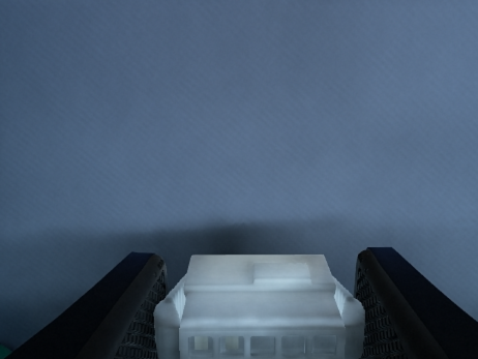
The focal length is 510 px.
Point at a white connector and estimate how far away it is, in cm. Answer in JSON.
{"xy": [265, 303], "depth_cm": 7.5}
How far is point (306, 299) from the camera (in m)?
0.077
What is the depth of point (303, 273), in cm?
8.1
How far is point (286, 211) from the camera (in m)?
0.121
